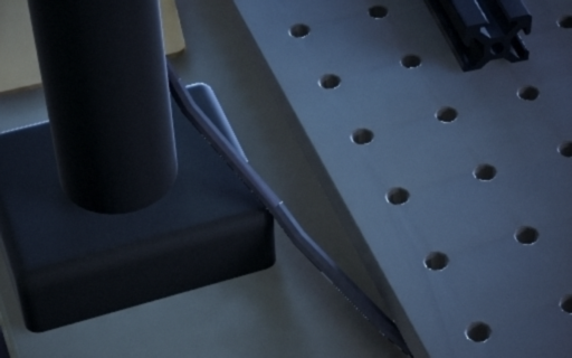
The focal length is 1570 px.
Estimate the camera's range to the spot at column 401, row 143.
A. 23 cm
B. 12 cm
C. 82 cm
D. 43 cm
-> D. 43 cm
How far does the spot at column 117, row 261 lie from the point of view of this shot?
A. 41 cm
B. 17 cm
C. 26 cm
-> A. 41 cm
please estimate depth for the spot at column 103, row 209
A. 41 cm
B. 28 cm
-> A. 41 cm
